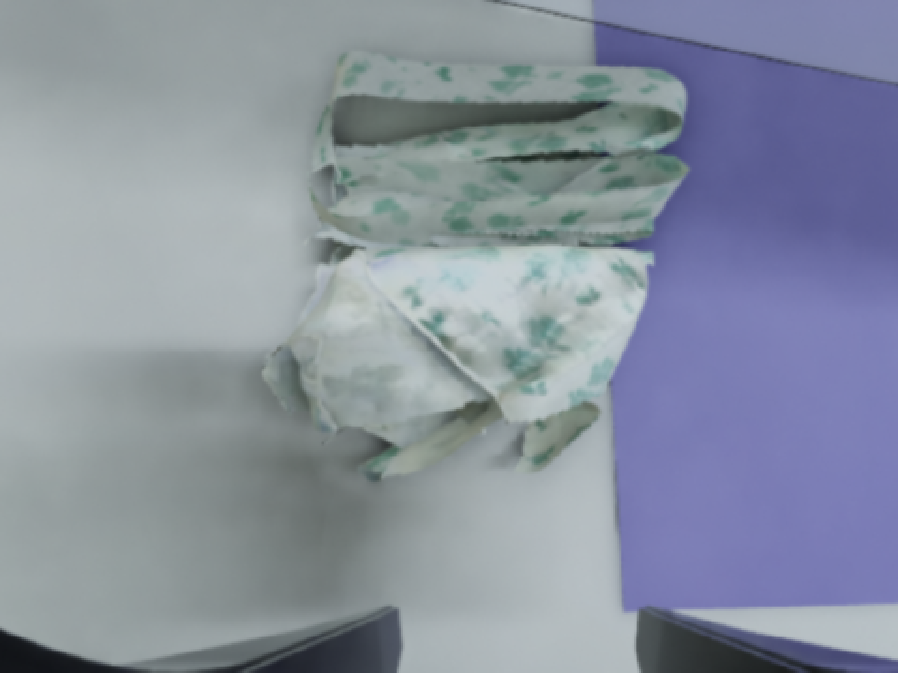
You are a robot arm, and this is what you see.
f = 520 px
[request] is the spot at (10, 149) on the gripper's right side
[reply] Nope
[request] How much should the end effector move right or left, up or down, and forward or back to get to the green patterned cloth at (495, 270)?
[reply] Left: 1 cm / up: 5 cm / forward: 11 cm
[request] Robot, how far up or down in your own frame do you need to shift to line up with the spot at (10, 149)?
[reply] Up: 9 cm
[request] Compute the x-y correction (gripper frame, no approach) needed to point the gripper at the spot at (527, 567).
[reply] Right: 1 cm / down: 11 cm
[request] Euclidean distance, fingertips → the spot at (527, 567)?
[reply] 17 cm
